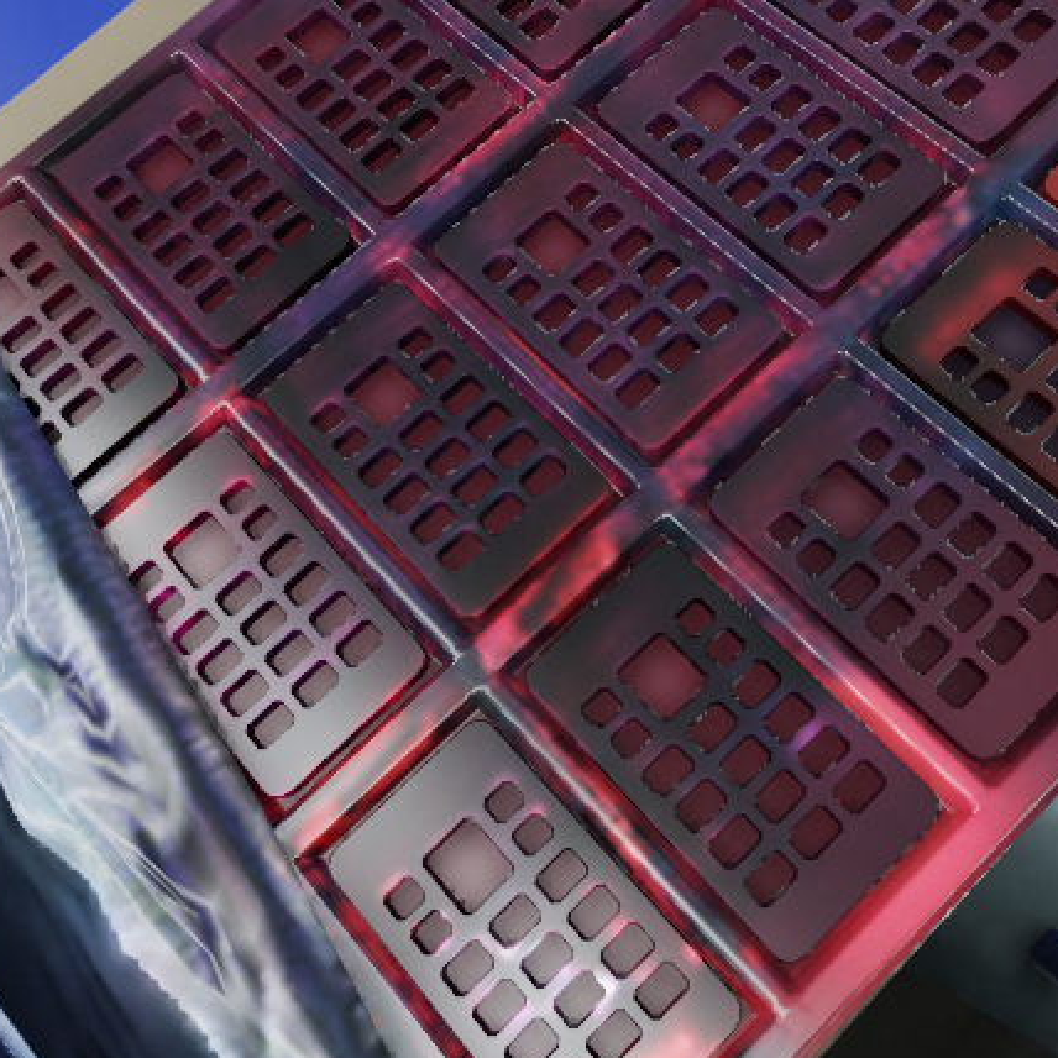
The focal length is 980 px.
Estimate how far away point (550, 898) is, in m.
0.26
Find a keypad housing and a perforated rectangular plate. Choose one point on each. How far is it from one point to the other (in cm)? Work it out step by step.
Keypad housing: pixel (161, 503), depth ≈ 30.5 cm
Perforated rectangular plate: pixel (807, 436), depth ≈ 28.9 cm
Gap across the image ≈ 19.7 cm
Depth gap = 30.5 − 28.9 = 1.6 cm
Distance = √(gap across the image² + depth gap²) = √(19.7² + 1.6²) = 19.8 cm
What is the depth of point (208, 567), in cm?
30.2
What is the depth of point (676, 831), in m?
0.26
